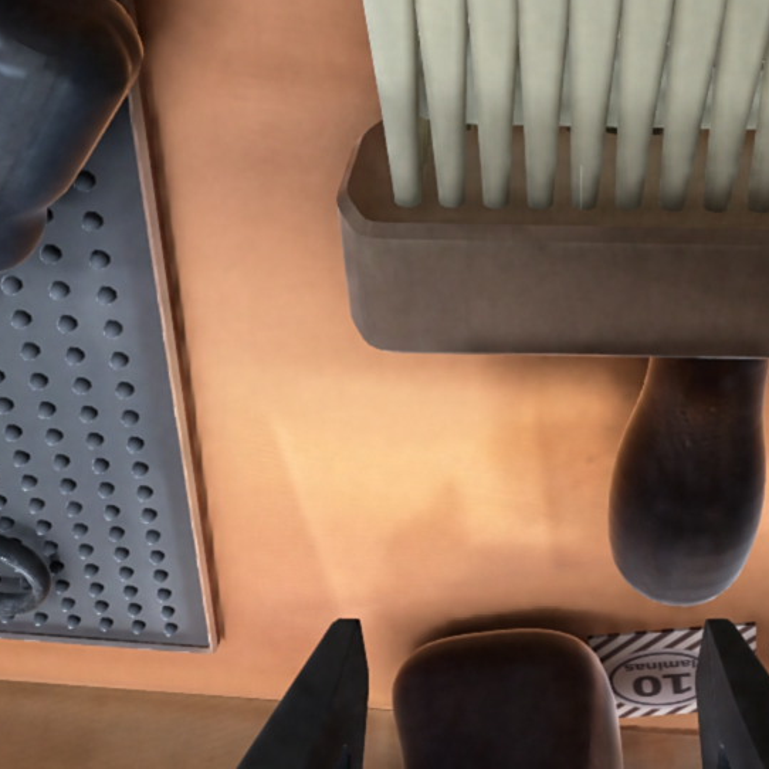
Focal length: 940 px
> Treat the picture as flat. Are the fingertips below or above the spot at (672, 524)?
Below.
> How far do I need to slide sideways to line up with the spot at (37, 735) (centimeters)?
Left by 13.6 centimeters.
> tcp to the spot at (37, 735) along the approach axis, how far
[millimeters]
Approximately 67 millimeters.
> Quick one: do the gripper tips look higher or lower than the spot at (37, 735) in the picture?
Higher.
